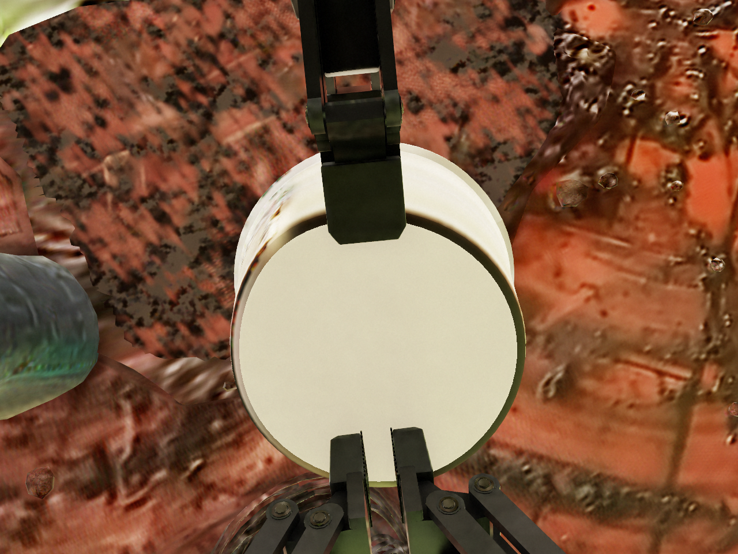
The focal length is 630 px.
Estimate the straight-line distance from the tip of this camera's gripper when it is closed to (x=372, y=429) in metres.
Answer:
0.006

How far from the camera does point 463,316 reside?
0.538 ft

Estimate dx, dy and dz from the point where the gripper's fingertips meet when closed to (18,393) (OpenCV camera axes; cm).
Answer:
(-11.5, -0.8, 2.5)

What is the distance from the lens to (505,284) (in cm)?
16.2

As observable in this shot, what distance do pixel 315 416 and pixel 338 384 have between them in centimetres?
1.2

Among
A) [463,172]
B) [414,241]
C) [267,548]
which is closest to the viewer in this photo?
[267,548]

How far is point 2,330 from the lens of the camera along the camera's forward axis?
7.14 inches

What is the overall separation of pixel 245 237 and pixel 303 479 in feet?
0.299

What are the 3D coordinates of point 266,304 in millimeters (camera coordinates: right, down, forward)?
(-26, 7, 163)

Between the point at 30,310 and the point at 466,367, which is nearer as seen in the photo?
the point at 466,367

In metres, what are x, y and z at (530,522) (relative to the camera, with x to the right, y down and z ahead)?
(0.035, 0.053, 0.137)

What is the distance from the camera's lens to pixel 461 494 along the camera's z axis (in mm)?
150

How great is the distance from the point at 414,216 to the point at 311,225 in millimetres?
26

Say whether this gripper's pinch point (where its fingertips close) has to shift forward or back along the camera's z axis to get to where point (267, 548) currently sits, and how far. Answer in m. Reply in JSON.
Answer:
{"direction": "back", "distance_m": 0.041}

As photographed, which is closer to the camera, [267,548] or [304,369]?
[267,548]

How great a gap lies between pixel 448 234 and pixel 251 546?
3.37 inches

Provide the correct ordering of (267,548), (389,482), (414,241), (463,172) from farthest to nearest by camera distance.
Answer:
(463,172)
(389,482)
(414,241)
(267,548)

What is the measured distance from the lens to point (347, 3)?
135mm

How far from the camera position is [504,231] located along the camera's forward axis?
221mm

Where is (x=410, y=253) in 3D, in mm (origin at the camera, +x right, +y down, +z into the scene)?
(10, -6, 159)

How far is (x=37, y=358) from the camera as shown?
0.200 m

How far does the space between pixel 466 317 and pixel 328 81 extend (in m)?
0.096

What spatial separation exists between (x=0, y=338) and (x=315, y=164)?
10.7 centimetres

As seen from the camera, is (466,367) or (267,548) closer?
(267,548)

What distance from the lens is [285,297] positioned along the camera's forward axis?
0.532ft

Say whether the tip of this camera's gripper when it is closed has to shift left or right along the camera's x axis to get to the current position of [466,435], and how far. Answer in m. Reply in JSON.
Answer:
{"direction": "right", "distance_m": 0.025}

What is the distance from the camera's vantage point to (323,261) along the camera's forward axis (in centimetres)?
15.9
